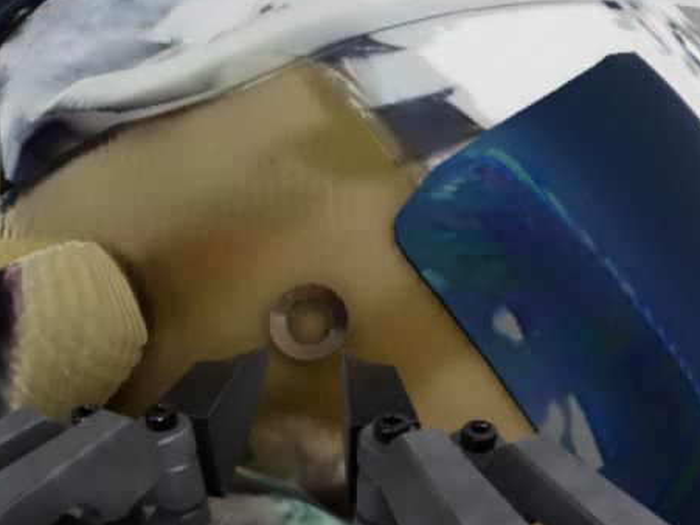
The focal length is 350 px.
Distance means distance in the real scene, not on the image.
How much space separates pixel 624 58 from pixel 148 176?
0.404 metres

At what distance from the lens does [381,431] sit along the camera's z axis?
0.154 feet

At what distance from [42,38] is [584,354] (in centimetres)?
54.8

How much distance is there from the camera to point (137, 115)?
177 mm

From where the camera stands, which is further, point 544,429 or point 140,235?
point 140,235

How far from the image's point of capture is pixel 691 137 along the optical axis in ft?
0.655

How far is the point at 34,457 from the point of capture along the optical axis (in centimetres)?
2.3

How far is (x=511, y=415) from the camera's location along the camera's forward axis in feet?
0.462

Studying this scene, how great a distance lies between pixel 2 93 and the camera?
188mm

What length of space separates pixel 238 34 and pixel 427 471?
0.242 metres

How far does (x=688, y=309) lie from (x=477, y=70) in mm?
212

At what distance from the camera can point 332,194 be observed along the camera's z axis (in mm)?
167

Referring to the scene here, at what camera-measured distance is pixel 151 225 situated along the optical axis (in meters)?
0.158

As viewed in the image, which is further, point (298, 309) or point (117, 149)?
point (117, 149)

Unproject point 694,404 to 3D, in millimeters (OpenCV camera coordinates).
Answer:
(221, 88, 134)

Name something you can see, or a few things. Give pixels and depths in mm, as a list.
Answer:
- small ring [277, 314]: 141 mm

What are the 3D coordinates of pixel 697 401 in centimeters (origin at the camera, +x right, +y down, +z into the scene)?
(22.5, 8.7, 13.5)

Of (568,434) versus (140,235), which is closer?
(568,434)
